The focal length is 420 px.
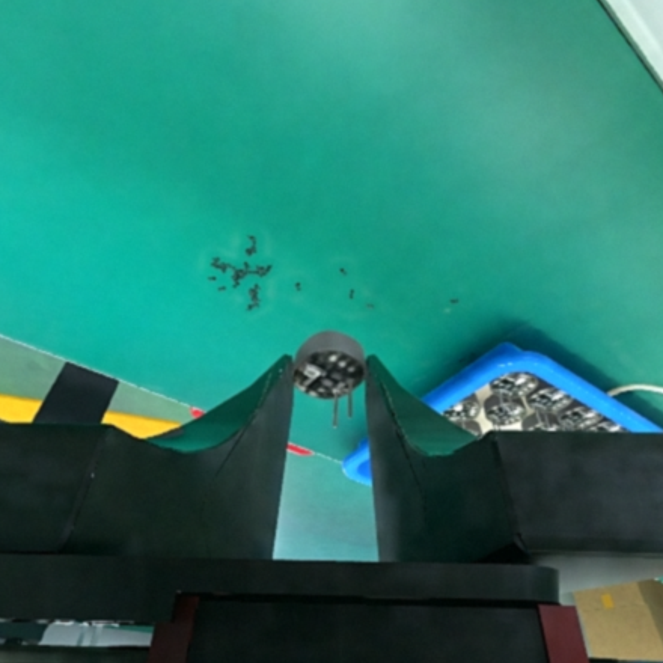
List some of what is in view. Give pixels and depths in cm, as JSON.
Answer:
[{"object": "round grey module", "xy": [330, 377], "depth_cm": 15.0}]

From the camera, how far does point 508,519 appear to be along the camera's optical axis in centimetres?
3.2

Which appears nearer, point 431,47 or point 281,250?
point 431,47

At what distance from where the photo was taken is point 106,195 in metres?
0.20

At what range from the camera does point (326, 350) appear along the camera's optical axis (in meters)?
0.14

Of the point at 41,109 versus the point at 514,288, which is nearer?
the point at 41,109

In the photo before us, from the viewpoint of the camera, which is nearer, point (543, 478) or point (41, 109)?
point (543, 478)

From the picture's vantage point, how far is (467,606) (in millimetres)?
29

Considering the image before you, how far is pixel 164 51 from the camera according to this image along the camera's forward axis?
15.9 centimetres

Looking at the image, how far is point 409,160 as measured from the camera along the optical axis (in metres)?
0.18

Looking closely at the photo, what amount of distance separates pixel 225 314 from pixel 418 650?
22.8cm

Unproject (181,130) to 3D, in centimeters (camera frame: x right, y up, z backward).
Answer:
(-5.9, 7.6, -17.6)

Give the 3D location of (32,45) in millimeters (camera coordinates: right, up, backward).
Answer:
(-103, 96, -160)

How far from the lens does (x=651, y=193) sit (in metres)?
0.18

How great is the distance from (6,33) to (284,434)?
0.544ft

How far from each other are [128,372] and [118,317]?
53 mm

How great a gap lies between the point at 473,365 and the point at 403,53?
0.17 m

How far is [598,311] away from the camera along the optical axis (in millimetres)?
230
